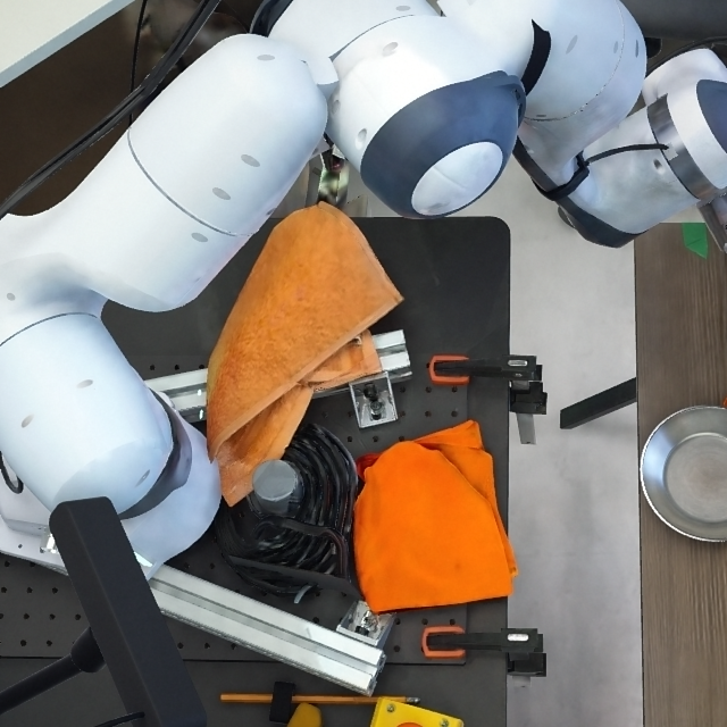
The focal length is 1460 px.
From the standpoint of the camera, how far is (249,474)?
1.36 m

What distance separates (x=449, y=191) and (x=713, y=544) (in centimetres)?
60.3

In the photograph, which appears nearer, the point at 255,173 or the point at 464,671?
the point at 255,173

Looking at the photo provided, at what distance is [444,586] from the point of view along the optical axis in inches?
52.63

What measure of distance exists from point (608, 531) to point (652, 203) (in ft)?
3.05

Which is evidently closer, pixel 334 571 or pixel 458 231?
pixel 334 571

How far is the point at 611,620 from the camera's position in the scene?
2071 mm

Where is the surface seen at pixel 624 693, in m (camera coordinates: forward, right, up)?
(2.037, 0.365, -0.462)

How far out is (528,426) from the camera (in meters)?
1.56

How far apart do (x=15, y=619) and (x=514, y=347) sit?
3.412ft

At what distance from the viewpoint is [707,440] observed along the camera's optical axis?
1433 mm

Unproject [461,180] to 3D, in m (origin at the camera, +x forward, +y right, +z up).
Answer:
(0.942, 0.064, 0.119)

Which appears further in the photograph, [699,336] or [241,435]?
[699,336]

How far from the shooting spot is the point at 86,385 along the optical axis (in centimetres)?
100.1

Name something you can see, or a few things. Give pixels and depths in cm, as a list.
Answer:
- orange cloth (454,524): 135.8 cm
- black orange clamp (451,368): 140.8 cm
- gray cylinder (282,495): 132.7 cm
- yellow pencil (328,698): 133.4 cm
- light orange towel (276,375): 137.6 cm

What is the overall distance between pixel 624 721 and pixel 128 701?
1.26 metres

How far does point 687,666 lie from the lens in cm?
135.9

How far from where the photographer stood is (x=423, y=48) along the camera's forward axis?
946mm
